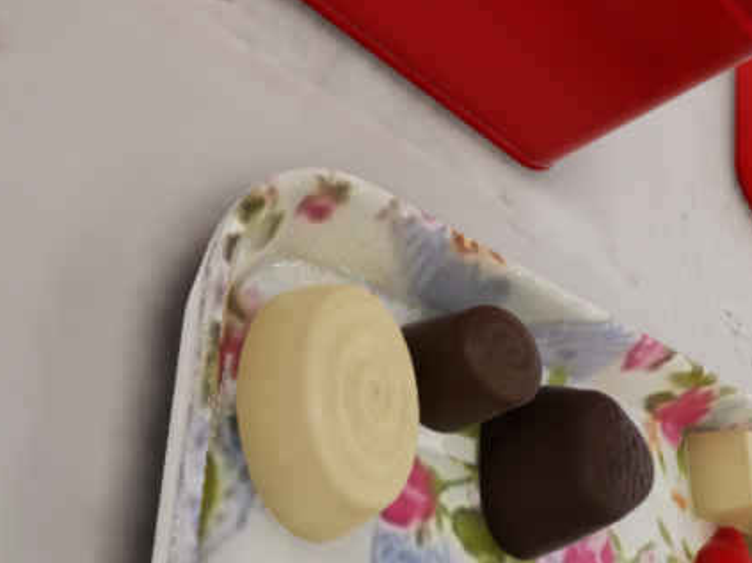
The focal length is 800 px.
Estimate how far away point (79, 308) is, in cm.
10.6
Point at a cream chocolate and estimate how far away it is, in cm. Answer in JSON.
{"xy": [333, 372], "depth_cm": 10.8}
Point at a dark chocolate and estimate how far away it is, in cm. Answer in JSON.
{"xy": [534, 494], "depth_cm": 13.5}
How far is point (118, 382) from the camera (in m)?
0.107
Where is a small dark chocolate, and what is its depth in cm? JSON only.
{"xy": [475, 384], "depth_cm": 12.4}
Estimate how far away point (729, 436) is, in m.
0.189
